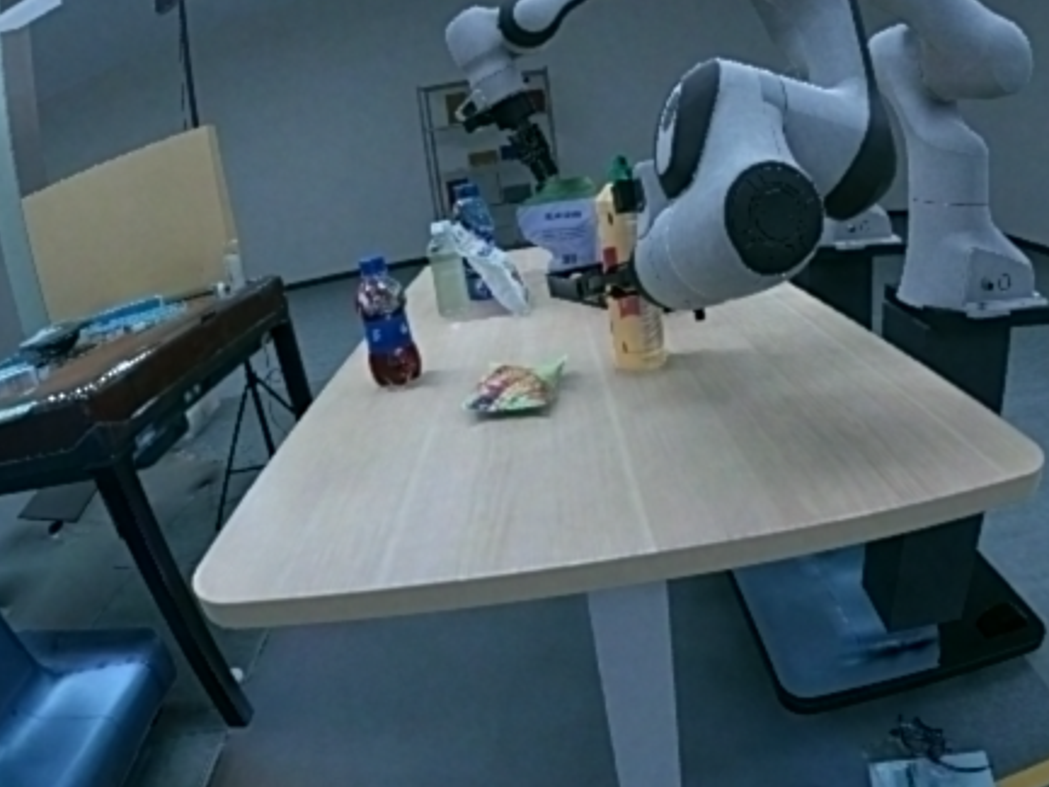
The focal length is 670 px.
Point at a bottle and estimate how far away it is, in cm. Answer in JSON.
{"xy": [444, 286], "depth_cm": 102.1}
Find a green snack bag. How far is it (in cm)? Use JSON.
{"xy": [534, 383], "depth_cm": 67.0}
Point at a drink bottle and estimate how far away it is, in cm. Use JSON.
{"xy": [376, 289], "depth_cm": 71.3}
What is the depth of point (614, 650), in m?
0.682
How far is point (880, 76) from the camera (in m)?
0.753
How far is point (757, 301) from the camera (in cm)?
95.2
